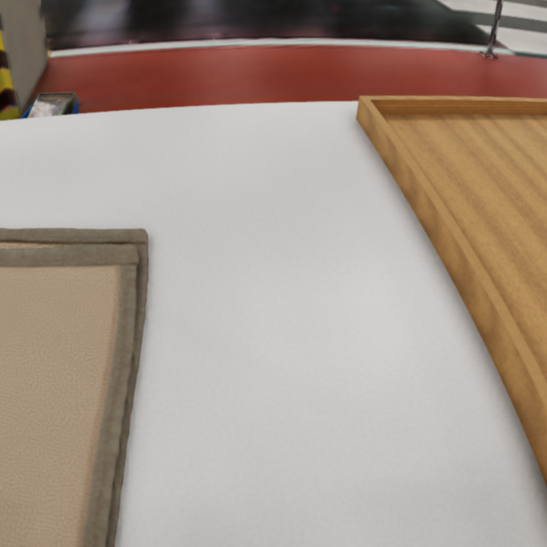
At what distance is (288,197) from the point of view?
0.372 metres

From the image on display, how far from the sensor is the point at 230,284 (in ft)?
1.008

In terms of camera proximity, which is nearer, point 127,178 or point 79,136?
point 127,178

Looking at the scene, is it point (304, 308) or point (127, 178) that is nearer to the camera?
point (304, 308)

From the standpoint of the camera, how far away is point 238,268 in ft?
1.041

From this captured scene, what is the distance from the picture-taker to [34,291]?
10.93 inches

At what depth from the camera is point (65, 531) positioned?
7.28 inches

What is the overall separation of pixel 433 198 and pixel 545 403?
0.167m

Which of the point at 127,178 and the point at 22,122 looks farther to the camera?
the point at 22,122

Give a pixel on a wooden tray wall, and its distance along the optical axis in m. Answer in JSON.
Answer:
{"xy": [521, 368], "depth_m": 0.251}

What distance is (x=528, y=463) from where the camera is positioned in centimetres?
23.3

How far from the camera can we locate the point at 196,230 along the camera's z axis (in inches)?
13.33

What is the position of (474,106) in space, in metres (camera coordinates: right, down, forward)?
(0.214, -0.164, 0.469)

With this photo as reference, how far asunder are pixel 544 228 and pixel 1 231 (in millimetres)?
410

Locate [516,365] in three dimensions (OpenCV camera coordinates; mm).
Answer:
(136, 54, 256)

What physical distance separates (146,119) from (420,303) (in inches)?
11.79

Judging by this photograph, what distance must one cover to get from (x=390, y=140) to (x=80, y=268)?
26.3 cm

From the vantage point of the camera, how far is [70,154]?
39.3 centimetres
